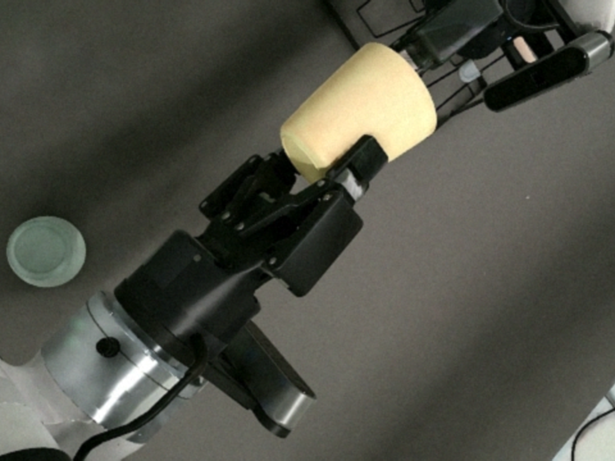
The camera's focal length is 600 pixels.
Query: how far away is the green cup located at (49, 241) from the camera in this shot
Measure in mm.
Result: The camera is 564 mm from the green cup located at (49, 241).
Query: What's the distance to the yellow cup located at (401, 97) from the camera position? Measure in mm.
Result: About 370 mm.
Query: How much distance separates the camera from the black cup holder located at (468, 71)? Measure in mm.
Result: About 643 mm.
Query: Along the viewing direction, how far away is the spot at (71, 387)? Measure in mm.
Result: Somewhere near 332 mm.
Query: does the spot at (613, 182) sit closer to the lens than the spot at (409, 108) does
(yes/no)
Result: no
Query: Along the viewing direction, how far away is the spot at (460, 363)? Measure in mm.
Result: Somewhere near 796 mm.
